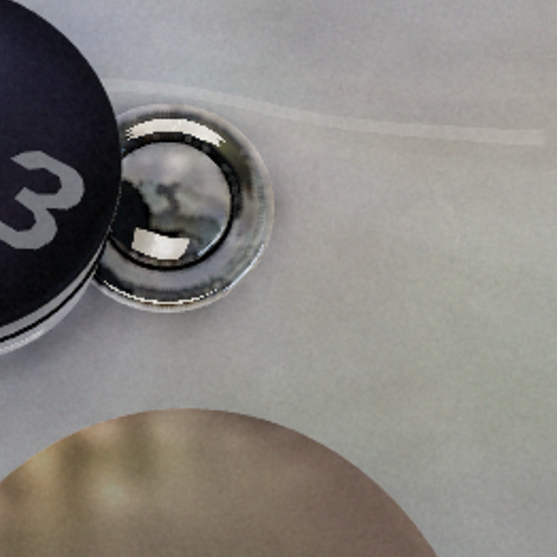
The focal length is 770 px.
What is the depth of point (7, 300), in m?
0.145
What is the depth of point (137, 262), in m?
0.202
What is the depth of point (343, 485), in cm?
10.5
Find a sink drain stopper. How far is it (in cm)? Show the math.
Pixel: (186, 198)
Edges: (163, 265), (184, 145)
Apparent span = √((184 - 163)² + (265 - 145)²) = 122 px
Physical span ≈ 3.2 cm
Depth = focal length · physical span / apparent span = 770 · 3.2 / 122 = 20.2 cm
